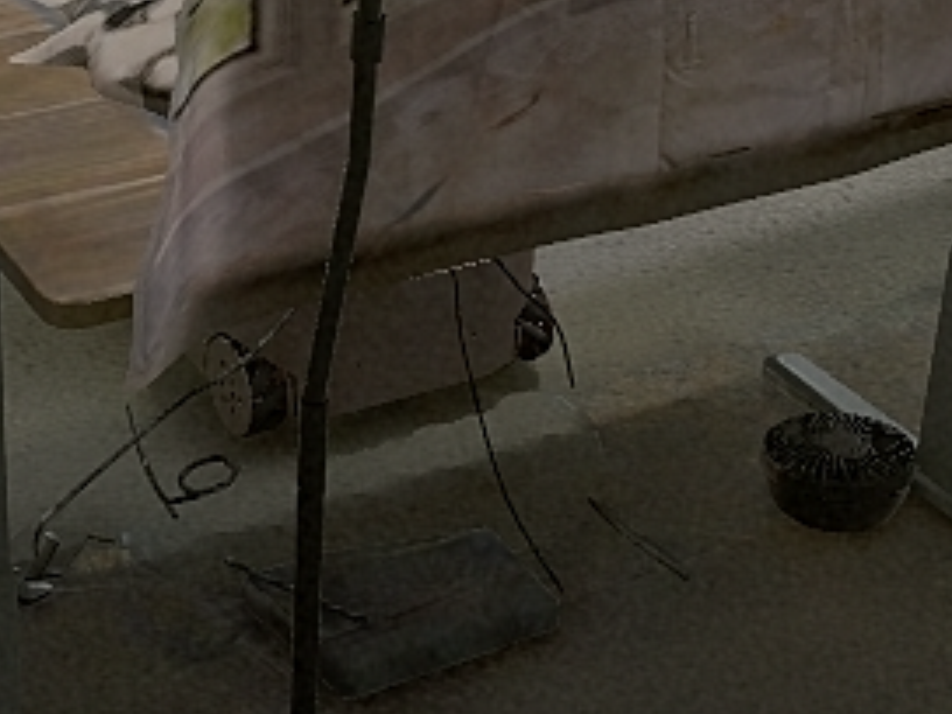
The span of the black fan @ (848, 491) from edge to edge is 0.2 metres.
